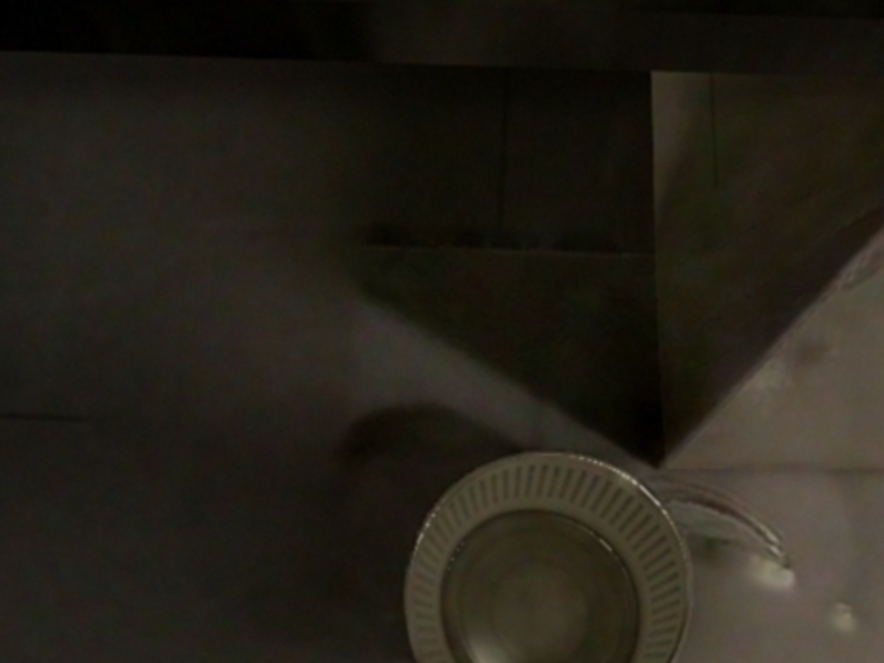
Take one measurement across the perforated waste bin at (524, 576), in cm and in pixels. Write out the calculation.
Physical span ≈ 19.4 cm
Opposite edges: (404, 602), (693, 602)
Span in pixels = 693 − 404 = 289 px
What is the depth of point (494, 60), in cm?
35.7
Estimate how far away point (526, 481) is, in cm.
87.6
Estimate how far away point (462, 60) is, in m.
0.357
